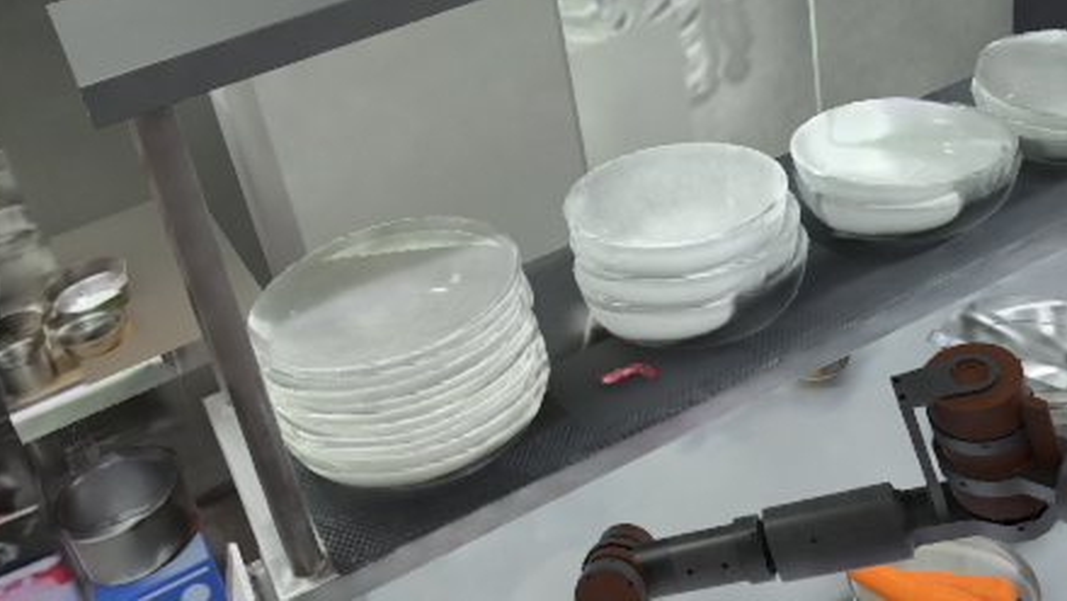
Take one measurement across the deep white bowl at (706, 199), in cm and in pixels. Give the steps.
True size ≈ 19.4 cm
Edges: (563, 209), (785, 209)
Apparent size = 785 - 563 = 222 px
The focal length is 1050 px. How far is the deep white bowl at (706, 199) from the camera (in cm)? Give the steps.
Distance from the camera = focal length × true size / apparent size = 1050 × 19.4 / 222 = 91.8 cm
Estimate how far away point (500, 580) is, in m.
1.382
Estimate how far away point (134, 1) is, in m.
0.785
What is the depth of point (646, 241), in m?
0.969
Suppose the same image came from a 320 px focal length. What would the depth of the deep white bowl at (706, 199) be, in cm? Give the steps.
Distance from the camera = focal length × true size / apparent size = 320 × 19.4 / 222 = 28.0 cm
